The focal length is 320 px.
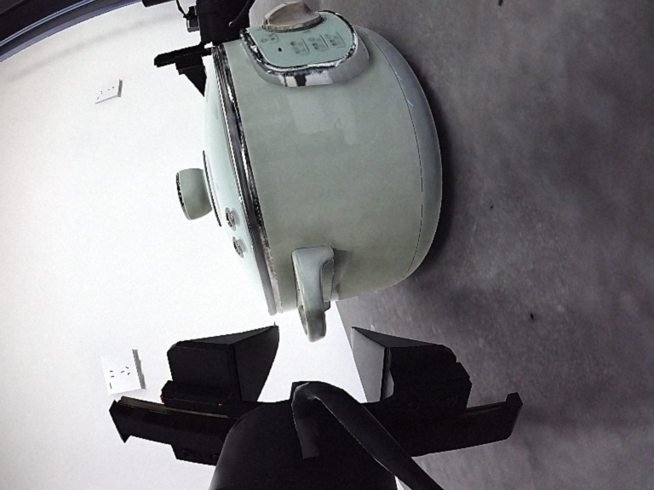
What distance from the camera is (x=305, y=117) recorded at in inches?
6.44

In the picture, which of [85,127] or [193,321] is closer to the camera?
[193,321]

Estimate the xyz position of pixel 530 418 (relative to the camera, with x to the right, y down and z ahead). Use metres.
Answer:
(0.142, 0.122, 0.172)

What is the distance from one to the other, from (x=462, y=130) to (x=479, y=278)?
0.333 feet

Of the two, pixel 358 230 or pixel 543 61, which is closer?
pixel 543 61

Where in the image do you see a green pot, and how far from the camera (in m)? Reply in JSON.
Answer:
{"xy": [375, 156], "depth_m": 0.173}

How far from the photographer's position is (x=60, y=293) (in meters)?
0.590

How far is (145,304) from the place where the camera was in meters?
0.622

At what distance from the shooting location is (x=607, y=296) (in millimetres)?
110

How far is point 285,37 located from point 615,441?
300mm

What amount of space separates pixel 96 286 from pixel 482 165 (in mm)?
778

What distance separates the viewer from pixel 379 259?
0.686ft

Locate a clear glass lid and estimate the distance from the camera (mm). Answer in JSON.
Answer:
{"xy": [204, 191], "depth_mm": 250}

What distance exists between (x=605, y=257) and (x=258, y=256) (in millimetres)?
179

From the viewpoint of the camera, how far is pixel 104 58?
2.850 feet

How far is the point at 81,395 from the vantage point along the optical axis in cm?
52.1

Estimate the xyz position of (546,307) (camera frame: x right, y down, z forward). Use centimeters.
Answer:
(12.4, 3.5, 15.2)

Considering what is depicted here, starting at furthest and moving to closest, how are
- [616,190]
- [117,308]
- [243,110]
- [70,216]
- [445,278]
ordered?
[70,216], [117,308], [445,278], [243,110], [616,190]

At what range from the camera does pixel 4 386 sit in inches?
18.60
